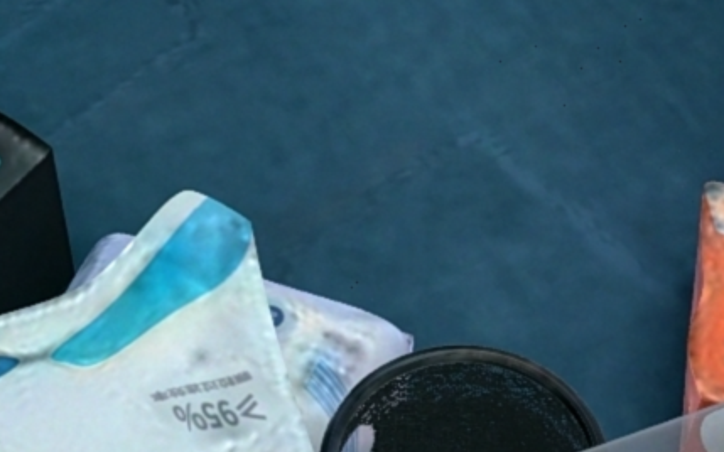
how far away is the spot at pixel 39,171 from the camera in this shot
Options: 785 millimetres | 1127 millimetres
785 millimetres
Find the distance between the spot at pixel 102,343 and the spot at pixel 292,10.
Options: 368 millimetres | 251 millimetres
251 millimetres
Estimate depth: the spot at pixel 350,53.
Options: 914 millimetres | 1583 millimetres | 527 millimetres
914 millimetres
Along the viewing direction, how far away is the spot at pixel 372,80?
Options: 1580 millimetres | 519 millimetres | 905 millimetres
905 millimetres
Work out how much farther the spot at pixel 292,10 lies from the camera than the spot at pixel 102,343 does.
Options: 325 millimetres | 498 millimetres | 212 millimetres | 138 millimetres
212 millimetres
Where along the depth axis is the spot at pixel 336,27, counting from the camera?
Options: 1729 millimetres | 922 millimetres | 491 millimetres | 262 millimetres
922 millimetres
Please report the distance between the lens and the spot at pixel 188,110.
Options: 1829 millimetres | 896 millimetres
896 millimetres
